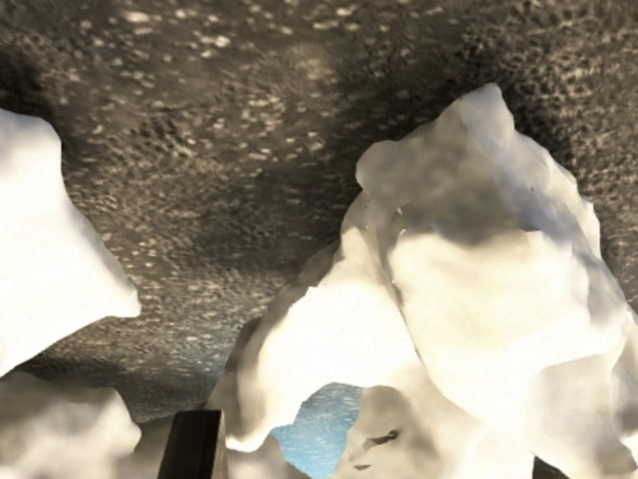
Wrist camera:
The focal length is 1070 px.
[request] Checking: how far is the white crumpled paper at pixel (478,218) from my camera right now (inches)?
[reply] The white crumpled paper at pixel (478,218) sits about 6.6 inches away.
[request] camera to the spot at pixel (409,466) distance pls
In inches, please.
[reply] 9.0 inches or so.
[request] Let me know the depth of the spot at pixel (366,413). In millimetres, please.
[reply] It's 251 millimetres away.
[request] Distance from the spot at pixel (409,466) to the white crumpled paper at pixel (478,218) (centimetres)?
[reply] Roughly 8.1 centimetres.
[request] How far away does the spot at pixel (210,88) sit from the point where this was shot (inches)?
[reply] Around 7.4 inches.
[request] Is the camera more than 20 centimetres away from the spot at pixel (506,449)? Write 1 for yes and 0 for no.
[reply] 1
